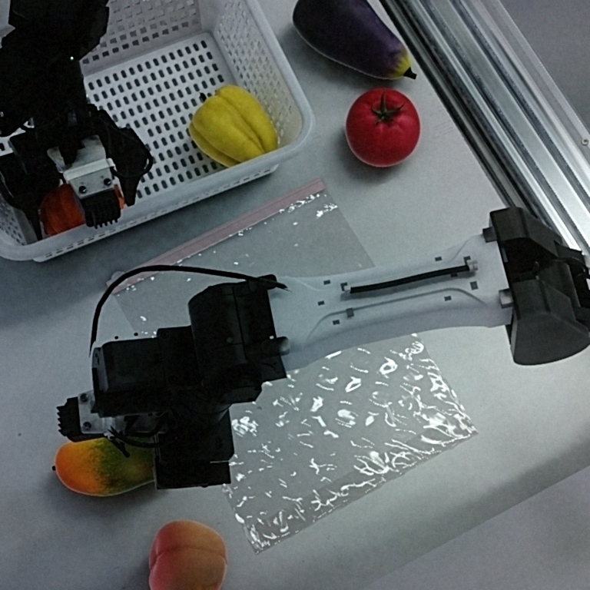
(1) Can you estimate how wide the red tomato at (380, 134) actually is?
Solution: approx. 8 centimetres
